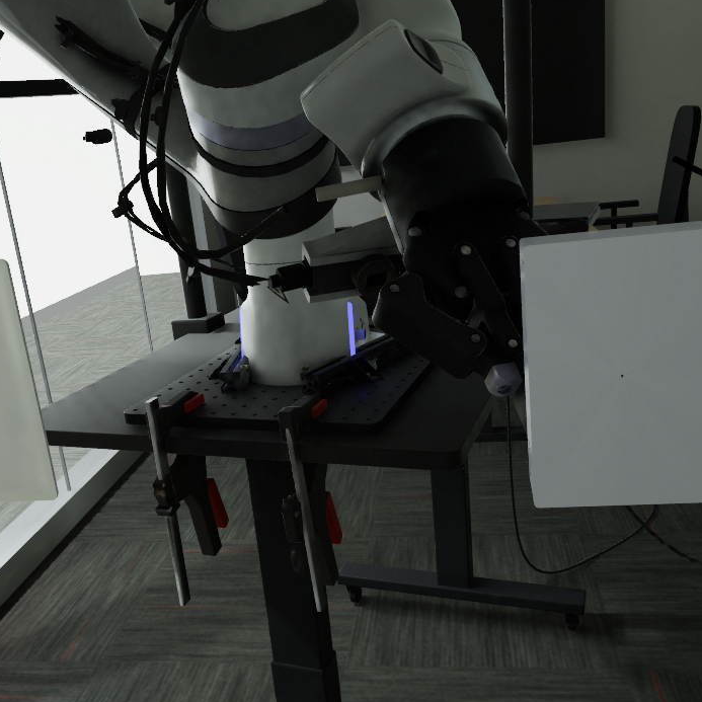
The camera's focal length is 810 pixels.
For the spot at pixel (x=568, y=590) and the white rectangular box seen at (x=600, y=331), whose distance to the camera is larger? The spot at pixel (x=568, y=590).
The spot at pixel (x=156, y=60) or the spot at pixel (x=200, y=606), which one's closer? The spot at pixel (x=156, y=60).
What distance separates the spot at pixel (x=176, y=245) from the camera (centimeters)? Approx. 46.4 cm.
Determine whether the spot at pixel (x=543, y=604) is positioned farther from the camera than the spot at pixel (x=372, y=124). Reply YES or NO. YES.
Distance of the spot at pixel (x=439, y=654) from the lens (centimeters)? Approx. 185.2 cm.
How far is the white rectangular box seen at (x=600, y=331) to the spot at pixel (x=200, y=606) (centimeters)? Approx. 199.1 cm.
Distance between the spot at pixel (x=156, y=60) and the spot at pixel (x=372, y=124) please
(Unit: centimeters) Approx. 11.9 cm.
